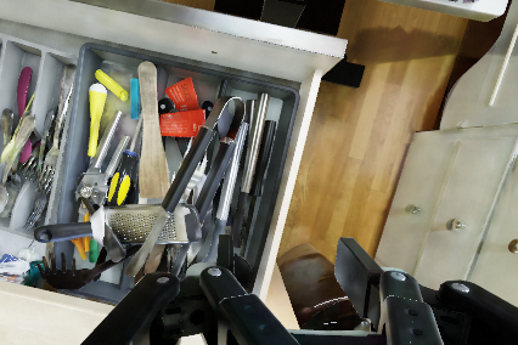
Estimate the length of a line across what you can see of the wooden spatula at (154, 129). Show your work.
True size ~ 20.3 cm
Edge pixels: (154, 64), (154, 197)
Apparent size = 197 - 64 = 133 px
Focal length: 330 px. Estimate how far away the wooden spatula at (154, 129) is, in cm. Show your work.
Distance = focal length * true size / apparent size = 330 * 20.3 / 133 = 50.4 cm
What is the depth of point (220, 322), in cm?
9.9
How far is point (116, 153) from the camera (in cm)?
53.4
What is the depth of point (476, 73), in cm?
94.0
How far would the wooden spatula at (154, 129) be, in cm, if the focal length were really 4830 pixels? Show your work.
Distance = focal length * true size / apparent size = 4830 * 20.3 / 133 = 737.2 cm
